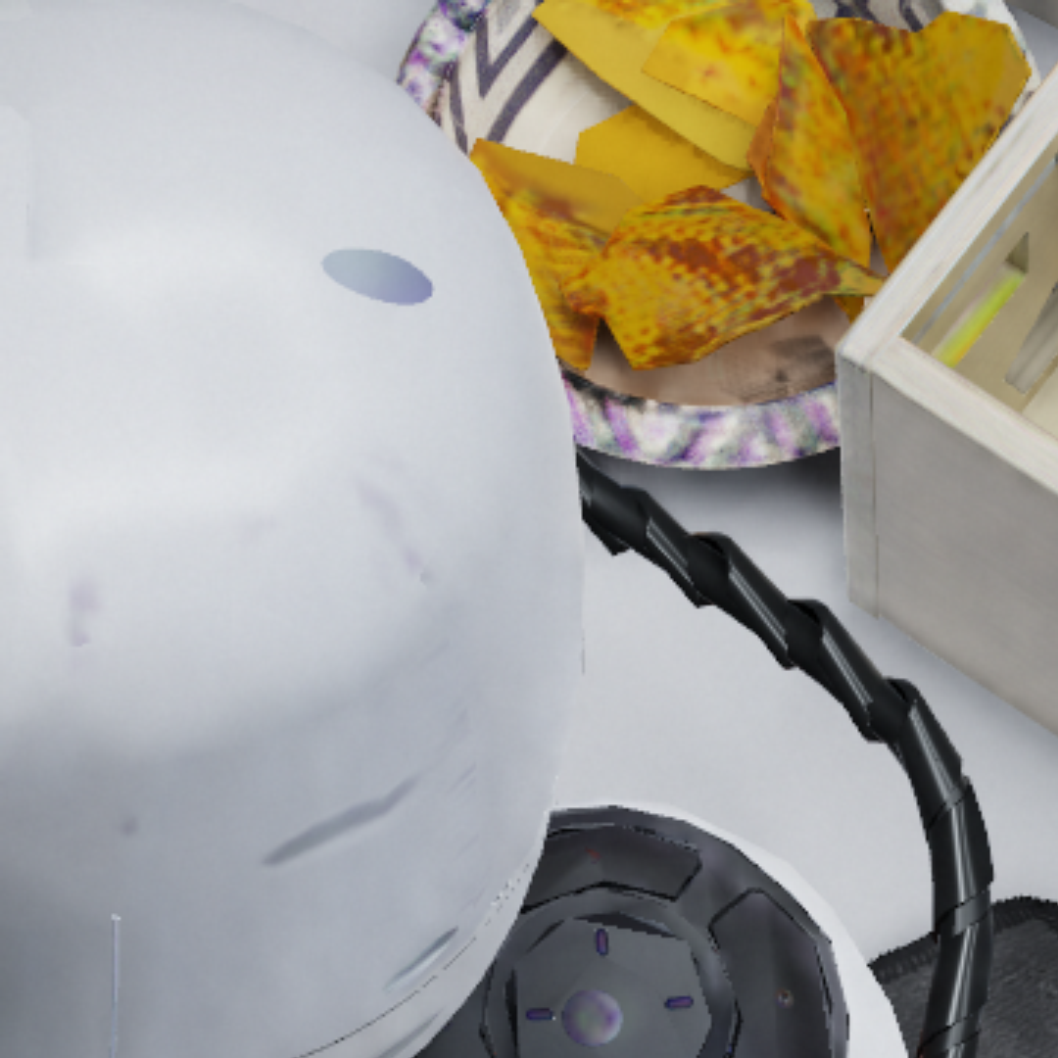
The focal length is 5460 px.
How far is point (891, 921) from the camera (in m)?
1.206
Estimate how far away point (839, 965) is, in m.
0.843
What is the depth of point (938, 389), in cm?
109.9
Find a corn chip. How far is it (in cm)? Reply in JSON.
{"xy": [815, 174], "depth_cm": 124.7}
